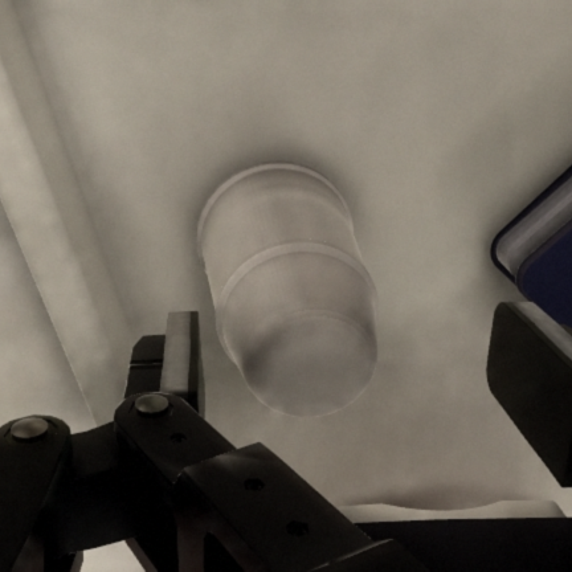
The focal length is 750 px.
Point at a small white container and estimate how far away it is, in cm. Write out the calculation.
Pixel: (277, 221)
Edge pixels: (214, 308), (366, 270)
Apparent size = √((366 − 214)² + (308 − 270)²) = 157 px
Real size ≈ 3.6 cm
Distance = focal length × real size / apparent size = 750 × 3.6 / 157 = 17.2 cm
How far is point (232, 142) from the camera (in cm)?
20.9
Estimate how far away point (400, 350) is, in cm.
24.2
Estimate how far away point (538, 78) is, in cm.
20.3
